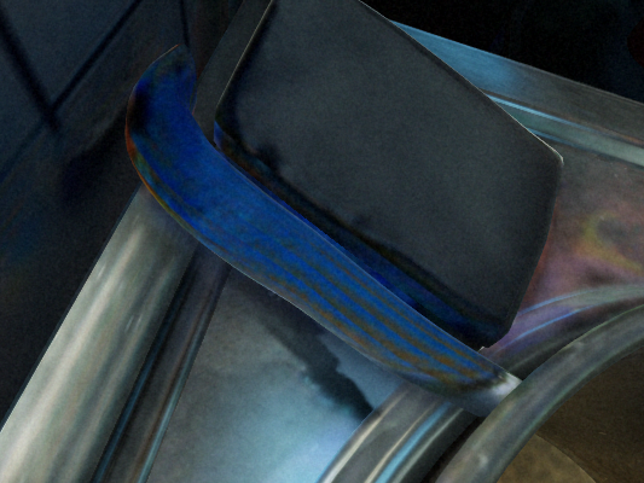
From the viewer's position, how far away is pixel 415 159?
6.67 inches

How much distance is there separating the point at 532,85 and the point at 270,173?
0.166 m

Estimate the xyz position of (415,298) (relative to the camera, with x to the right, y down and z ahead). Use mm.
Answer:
(33, 20, 152)

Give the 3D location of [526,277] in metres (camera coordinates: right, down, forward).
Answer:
(0.076, 0.013, 0.161)

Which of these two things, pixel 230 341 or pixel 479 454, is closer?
pixel 479 454

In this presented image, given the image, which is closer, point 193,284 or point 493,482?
point 493,482

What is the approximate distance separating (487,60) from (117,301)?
0.219 meters

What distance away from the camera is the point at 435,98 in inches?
7.53

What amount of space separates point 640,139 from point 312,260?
0.206 m

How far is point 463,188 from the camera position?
0.171m

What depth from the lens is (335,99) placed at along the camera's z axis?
17.1 cm

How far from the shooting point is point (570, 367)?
0.122 metres

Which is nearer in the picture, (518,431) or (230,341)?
(518,431)

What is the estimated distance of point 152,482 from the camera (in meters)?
0.129

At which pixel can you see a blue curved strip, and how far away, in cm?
(313, 272), 13.0 cm

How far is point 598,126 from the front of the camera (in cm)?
22.7

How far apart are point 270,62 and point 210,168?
0.201 ft

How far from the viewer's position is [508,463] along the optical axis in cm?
10.9
